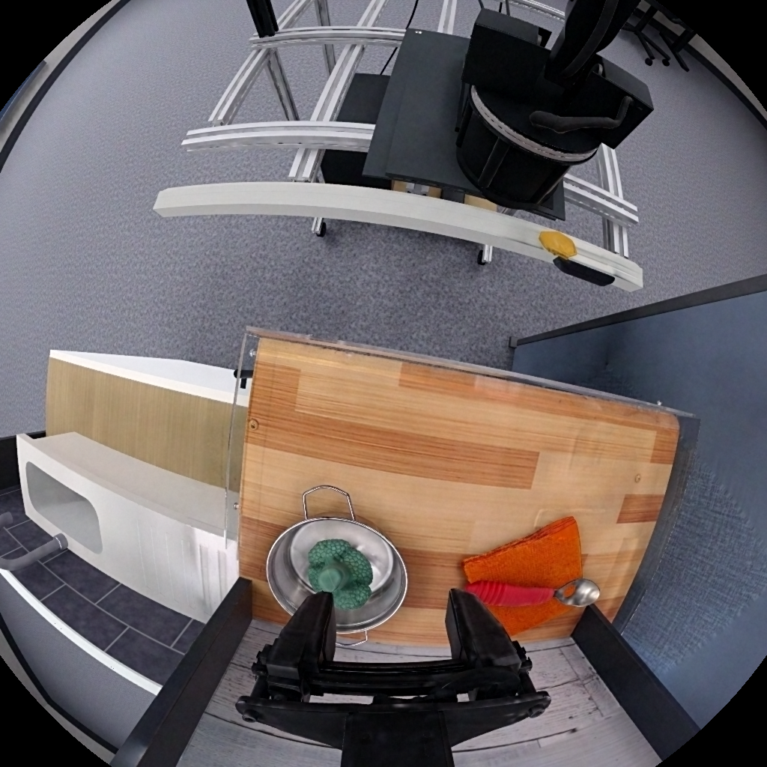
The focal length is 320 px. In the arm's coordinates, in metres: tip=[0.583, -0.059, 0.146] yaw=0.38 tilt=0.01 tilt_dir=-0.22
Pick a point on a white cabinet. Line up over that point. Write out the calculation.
White cabinet: pixel (147, 374)
Spot straight below the gripper: (388, 541)
Error right in the image ≈ -0.306 m
Error up in the image ≈ 0.112 m
Image right, in the arm's axes = (cos(yaw), sin(yaw)) = (cos(0.38), sin(0.38)) = (0.929, 0.371)
Image up, in the arm's axes = (-sin(yaw), cos(yaw)) = (-0.371, 0.929)
Move = error right × image right + error up × image up = -0.306 × (0.929, 0.371) + 0.112 × (-0.371, 0.929) = (-0.326, -0.009) m
Goal = tip + move = (0.583, -0.059) + (-0.326, -0.009) = (0.257, -0.068) m
Length of the move = √((-0.326)² + (-0.009)²) = 0.326 m
Lined up before the move (within 0.02 m)? 0.326 ≥ 0.02, so no
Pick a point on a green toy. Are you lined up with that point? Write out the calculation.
Green toy: pixel (354, 569)
Spot straight below the gripper: (388, 541)
Error right in the image ≈ -0.024 m
Error up in the image ≈ -0.027 m
Image right, in the arm's axes = (cos(yaw), sin(yaw)) = (cos(0.38), sin(0.38)) = (0.929, 0.371)
Image up, in the arm's axes = (-sin(yaw), cos(yaw)) = (-0.371, 0.929)
Move = error right × image right + error up × image up = -0.024 × (0.929, 0.371) + (-0.027) × (-0.371, 0.929) = (-0.012, -0.034) m
Goal = tip + move = (0.583, -0.059) + (-0.012, -0.034) = (0.571, -0.093) m
Length of the move = √((-0.012)² + (-0.034)²) = 0.036 m
Lined up (within 0.02 m)? 0.036 ≥ 0.02, so no
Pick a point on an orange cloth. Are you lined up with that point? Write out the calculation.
Orange cloth: pixel (539, 567)
Spot straight below the gripper: (388, 541)
Error right in the image ≈ 0.126 m
Error up in the image ≈ -0.050 m
Image right, in the arm's axes = (cos(yaw), sin(yaw)) = (cos(0.38), sin(0.38)) = (0.929, 0.371)
Image up, in the arm's axes = (-sin(yaw), cos(yaw)) = (-0.371, 0.929)
Move = error right × image right + error up × image up = 0.126 × (0.929, 0.371) + (-0.050) × (-0.371, 0.929) = (0.136, 0.000) m
Goal = tip + move = (0.583, -0.059) + (0.136, 0.000) = (0.719, -0.059) m
Length of the move = √(0.136² + 0.000²) = 0.136 m
Lined up (within 0.02 m)? 0.136 ≥ 0.02, so no
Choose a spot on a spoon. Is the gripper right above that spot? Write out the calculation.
Spoon: pixel (501, 591)
Spot straight below the gripper: (388, 541)
Error right in the image ≈ 0.090 m
Error up in the image ≈ -0.061 m
Image right, in the arm's axes = (cos(yaw), sin(yaw)) = (cos(0.38), sin(0.38)) = (0.929, 0.371)
Image up, in the arm's axes = (-sin(yaw), cos(yaw)) = (-0.371, 0.929)
Move = error right × image right + error up × image up = 0.090 × (0.929, 0.371) + (-0.061) × (-0.371, 0.929) = (0.106, -0.023) m
Goal = tip + move = (0.583, -0.059) + (0.106, -0.023) = (0.689, -0.082) m
Length of the move = √(0.106² + (-0.023)²) = 0.108 m
Lined up (within 0.02 m)? 0.108 ≥ 0.02, so no
